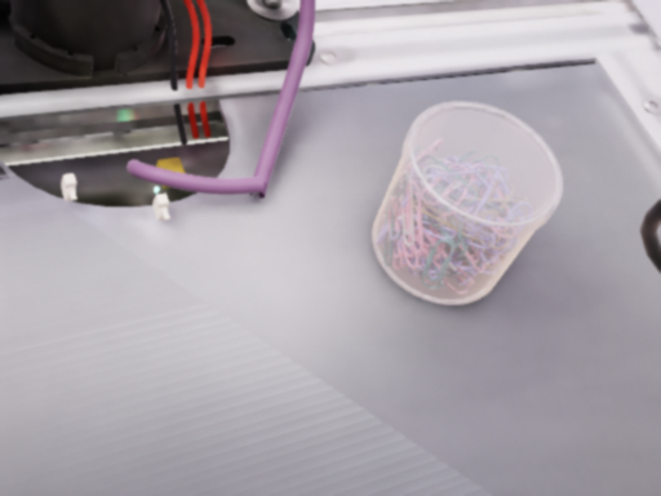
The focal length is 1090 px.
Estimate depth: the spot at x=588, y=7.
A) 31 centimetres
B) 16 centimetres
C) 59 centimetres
C
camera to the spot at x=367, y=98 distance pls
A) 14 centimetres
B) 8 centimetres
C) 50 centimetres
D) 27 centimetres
C
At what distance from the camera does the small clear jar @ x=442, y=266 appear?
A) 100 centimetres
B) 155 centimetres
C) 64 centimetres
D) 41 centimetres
D
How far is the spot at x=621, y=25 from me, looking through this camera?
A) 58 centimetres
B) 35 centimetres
A
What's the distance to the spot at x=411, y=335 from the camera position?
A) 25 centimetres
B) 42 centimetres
B
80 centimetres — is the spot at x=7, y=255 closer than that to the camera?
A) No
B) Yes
B
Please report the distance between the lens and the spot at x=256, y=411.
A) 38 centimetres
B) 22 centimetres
A
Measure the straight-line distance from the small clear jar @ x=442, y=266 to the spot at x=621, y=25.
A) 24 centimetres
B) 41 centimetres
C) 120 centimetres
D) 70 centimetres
A
